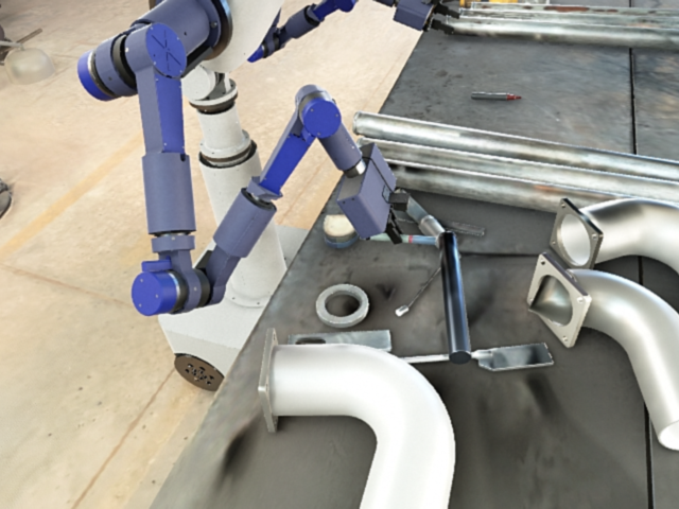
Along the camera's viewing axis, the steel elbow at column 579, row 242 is 1.01 m out.
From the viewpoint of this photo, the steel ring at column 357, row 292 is 0.97 m away.
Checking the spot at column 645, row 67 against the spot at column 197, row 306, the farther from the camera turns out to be the spot at column 645, row 67.
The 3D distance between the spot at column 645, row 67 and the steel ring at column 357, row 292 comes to 1.07 m.
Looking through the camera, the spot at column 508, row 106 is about 1.39 m away.
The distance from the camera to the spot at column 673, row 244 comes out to 0.91 m.
